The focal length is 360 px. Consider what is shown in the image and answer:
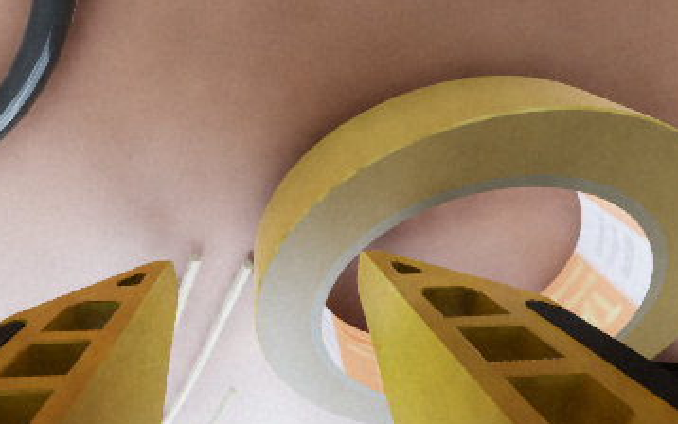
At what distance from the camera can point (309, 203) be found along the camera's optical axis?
74mm

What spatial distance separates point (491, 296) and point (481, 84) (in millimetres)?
42

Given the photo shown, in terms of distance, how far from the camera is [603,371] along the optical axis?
0.205ft

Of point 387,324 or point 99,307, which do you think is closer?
point 99,307

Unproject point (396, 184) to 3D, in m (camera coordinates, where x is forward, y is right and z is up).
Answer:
(0.074, 0.009, 0.006)

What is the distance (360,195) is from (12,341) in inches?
2.65

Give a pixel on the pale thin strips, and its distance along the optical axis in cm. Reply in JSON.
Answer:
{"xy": [241, 282], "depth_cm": 10.5}

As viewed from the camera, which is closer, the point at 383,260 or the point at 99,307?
the point at 99,307

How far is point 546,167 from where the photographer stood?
3.08 inches

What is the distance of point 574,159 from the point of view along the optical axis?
0.08 metres

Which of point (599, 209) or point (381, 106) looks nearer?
point (381, 106)

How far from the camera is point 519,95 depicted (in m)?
0.07

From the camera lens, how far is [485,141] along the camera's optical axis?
7.2 cm

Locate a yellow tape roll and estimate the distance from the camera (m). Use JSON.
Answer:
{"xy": [338, 190], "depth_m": 0.072}

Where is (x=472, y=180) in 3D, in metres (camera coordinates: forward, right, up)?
(0.077, 0.023, 0.008)

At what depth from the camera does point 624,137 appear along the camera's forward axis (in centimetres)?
7.7

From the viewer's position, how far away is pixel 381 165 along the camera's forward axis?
0.230 feet

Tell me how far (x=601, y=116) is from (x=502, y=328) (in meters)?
0.04

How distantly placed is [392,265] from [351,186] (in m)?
0.03
